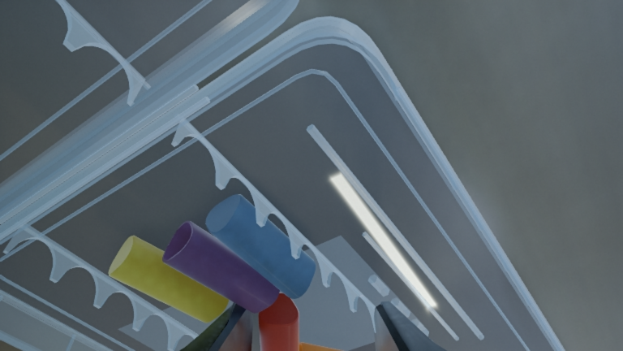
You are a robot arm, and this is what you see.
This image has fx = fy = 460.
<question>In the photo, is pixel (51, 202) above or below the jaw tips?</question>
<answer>above</answer>
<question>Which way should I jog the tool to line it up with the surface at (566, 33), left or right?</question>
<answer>right</answer>
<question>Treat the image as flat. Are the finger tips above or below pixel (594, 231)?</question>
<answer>below</answer>
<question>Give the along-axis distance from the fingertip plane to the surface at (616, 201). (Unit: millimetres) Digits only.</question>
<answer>7</answer>
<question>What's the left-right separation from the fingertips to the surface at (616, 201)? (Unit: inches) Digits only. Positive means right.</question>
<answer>3.3</answer>
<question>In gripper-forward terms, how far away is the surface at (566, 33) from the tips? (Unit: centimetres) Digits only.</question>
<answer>0.8</answer>
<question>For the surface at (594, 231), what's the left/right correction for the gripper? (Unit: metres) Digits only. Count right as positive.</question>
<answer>0.081</answer>
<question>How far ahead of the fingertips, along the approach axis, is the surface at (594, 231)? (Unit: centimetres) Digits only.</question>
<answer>0.7</answer>
